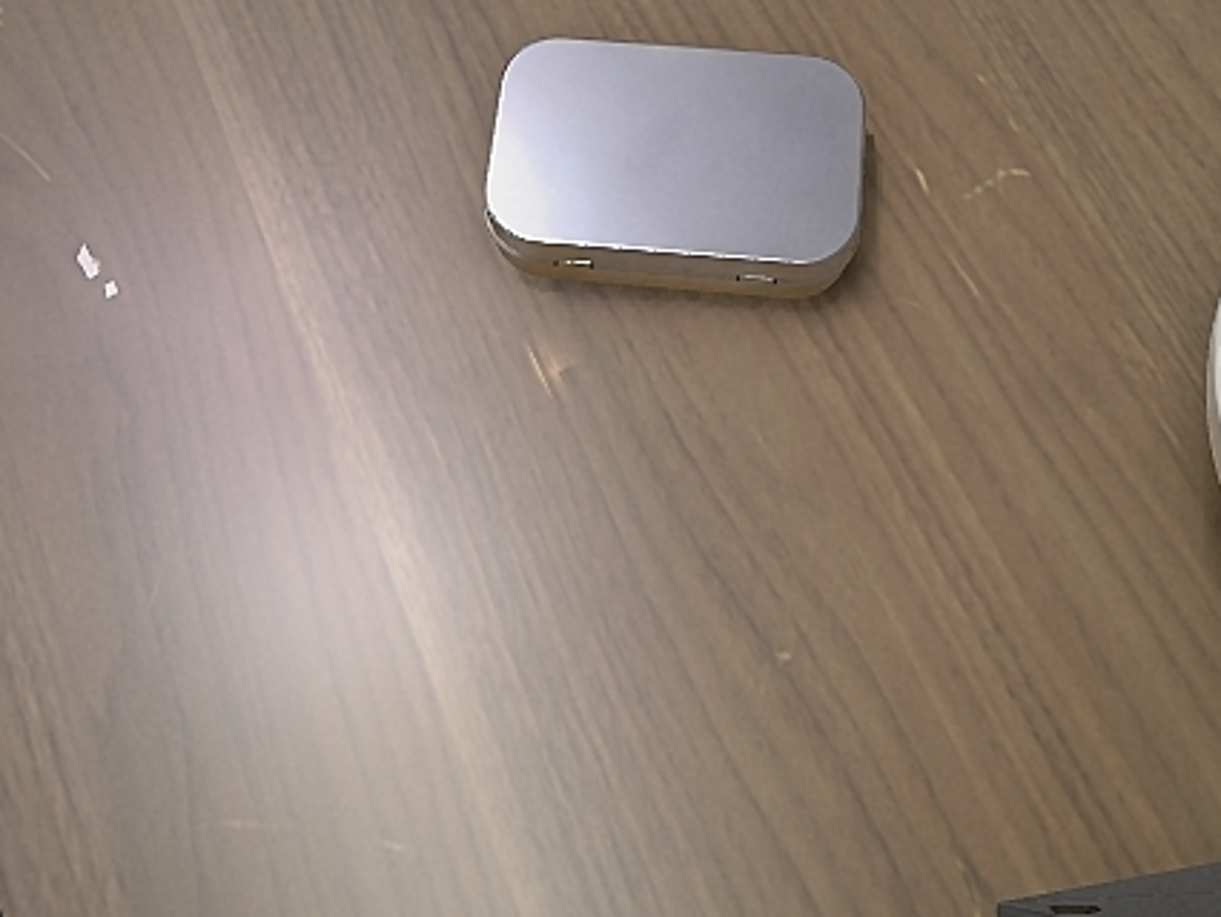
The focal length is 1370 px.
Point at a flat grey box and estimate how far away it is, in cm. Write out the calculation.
Location: (729, 167)
Opposite edges: (490, 150), (862, 181)
Size in the image = sqrt((862 - 490)^2 + (181 - 150)^2) = 373 px
Physical size: about 9.4 cm
Depth = focal length * physical size / size in the image = 1370 * 9.4 / 373 = 34.5 cm
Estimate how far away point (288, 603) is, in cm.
33.4
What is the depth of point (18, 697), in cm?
32.9
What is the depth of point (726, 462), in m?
0.343
